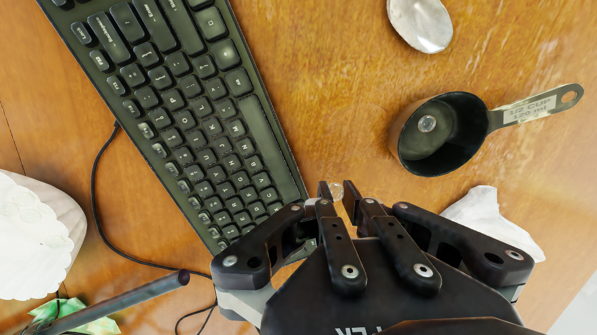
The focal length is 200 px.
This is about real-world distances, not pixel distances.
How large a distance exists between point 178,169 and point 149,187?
0.210ft

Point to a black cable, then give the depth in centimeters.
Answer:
(92, 174), 22.3 centimeters

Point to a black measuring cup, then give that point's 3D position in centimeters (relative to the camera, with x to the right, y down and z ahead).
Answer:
[434, 154], at (15.4, -1.5, 21.7)

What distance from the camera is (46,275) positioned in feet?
0.75

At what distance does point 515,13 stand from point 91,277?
57.1 centimetres

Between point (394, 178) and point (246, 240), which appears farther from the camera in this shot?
point (394, 178)

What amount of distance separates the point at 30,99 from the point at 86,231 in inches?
6.00

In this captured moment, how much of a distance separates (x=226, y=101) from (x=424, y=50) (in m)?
0.18

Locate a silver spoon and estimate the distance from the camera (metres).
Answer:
[424,17], 0.175 metres

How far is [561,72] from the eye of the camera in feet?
0.64

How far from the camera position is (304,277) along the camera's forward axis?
72 mm

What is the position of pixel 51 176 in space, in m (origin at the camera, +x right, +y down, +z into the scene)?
(-0.271, 0.011, 0.227)

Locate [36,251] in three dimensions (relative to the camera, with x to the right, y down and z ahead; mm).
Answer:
(-313, 102, 246)

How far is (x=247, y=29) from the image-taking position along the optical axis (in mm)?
184

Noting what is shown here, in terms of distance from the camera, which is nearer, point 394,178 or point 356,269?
point 356,269

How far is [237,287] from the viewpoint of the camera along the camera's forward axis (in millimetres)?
74

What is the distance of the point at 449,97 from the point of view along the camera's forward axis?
184mm

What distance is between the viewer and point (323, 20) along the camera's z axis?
0.596 ft

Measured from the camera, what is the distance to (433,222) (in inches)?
3.90

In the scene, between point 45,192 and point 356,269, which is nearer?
point 356,269
